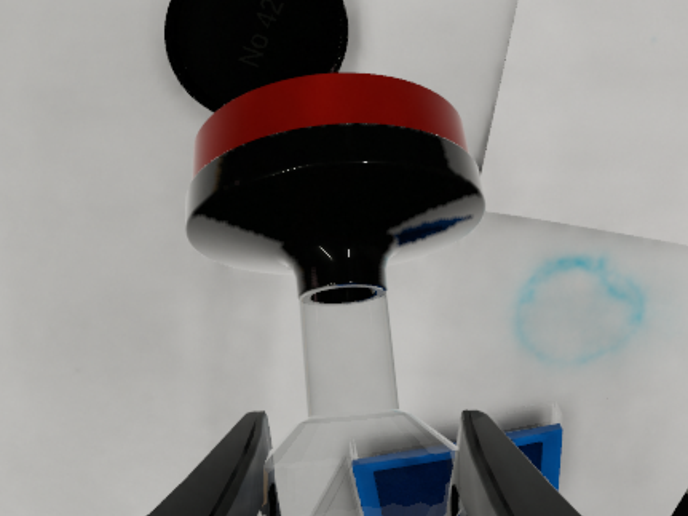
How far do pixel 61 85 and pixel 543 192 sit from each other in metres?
0.16

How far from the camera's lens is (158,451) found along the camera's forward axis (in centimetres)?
23.6

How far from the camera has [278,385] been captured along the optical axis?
0.732 ft

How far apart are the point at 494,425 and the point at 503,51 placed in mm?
128

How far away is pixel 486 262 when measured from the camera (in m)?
0.20

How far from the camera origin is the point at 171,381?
8.73 inches

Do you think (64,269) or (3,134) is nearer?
(3,134)

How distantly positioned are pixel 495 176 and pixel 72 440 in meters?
0.20

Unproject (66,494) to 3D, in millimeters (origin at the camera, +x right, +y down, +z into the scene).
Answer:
(-132, 112, 248)

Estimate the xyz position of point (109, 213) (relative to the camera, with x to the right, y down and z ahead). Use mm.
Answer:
(-80, -16, 193)

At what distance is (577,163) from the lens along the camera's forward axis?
0.19 m

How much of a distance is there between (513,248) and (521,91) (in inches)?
2.15

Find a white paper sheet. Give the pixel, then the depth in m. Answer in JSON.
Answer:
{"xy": [596, 72], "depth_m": 0.175}

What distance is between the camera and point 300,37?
170 millimetres

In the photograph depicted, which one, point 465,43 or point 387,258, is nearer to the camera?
point 387,258

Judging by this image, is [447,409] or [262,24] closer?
[262,24]

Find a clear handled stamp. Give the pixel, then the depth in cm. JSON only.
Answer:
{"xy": [281, 184], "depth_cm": 8.2}

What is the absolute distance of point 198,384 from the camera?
22.2cm

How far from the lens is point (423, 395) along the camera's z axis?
0.23 m
